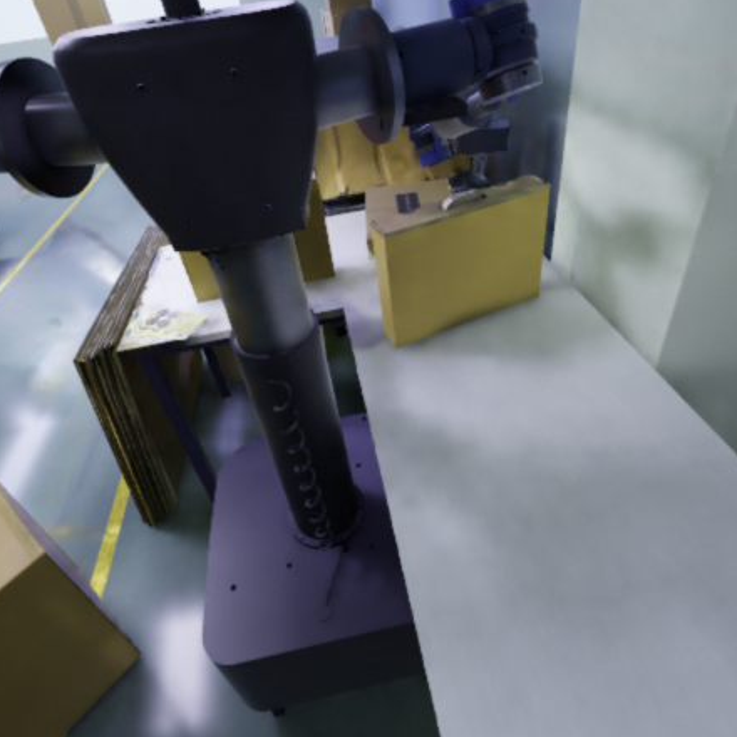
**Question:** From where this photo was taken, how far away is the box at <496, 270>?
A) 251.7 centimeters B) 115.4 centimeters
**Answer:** B

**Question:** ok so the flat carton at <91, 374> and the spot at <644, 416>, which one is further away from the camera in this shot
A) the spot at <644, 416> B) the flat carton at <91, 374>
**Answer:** B

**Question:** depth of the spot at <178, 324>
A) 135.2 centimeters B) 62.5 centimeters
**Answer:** A

